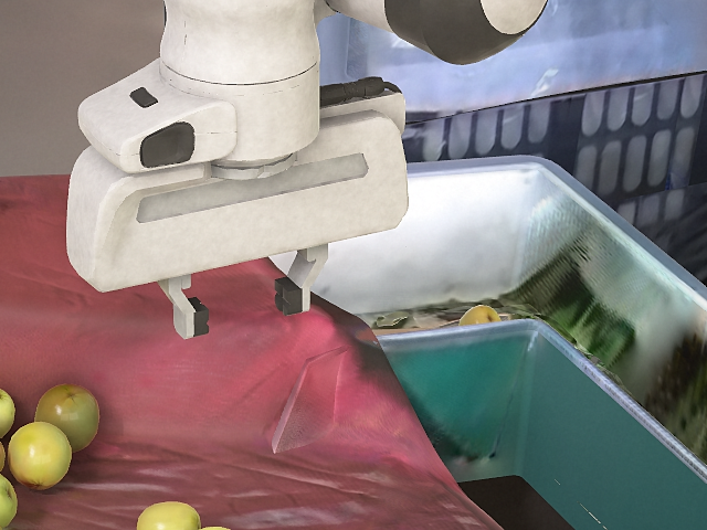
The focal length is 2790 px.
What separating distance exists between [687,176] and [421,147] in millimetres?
260

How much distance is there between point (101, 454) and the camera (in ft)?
5.569

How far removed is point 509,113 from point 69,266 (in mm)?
445

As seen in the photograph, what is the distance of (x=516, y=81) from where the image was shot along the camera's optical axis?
2.015 metres

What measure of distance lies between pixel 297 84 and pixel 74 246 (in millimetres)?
156

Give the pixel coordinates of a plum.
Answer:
(38, 458)

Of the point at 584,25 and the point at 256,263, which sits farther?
the point at 584,25

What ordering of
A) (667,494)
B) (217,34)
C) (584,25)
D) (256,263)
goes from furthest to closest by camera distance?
1. (584,25)
2. (256,263)
3. (667,494)
4. (217,34)

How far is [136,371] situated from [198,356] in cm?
3.9

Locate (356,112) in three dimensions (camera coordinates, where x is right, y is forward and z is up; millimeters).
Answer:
(2, 1586, 87)

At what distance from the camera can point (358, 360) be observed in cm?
171.1

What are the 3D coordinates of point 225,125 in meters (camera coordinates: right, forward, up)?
(-0.069, 1.507, 0.076)

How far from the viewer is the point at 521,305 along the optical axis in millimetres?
1975

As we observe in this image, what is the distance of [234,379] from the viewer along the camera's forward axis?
170.2cm

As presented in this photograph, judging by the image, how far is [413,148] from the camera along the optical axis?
2.012m

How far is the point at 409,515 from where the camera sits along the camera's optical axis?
1.679m

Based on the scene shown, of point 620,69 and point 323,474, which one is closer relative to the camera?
point 323,474

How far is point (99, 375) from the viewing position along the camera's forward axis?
5.569ft
